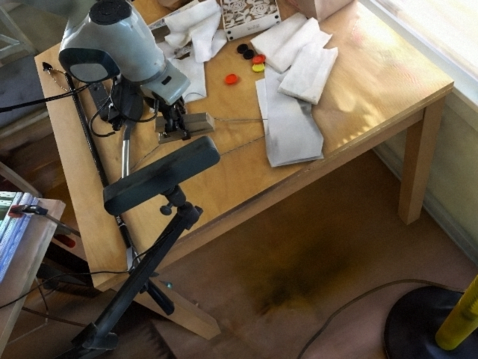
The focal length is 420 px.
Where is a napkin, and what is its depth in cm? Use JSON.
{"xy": [285, 41], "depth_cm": 109.7}
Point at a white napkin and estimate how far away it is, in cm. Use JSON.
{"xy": [182, 24], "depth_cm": 118.6}
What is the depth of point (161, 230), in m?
0.929
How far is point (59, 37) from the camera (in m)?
2.123
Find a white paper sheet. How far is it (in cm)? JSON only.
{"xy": [283, 132], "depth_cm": 95.6}
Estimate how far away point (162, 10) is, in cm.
134.0
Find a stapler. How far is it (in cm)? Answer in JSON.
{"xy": [203, 119], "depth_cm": 94.7}
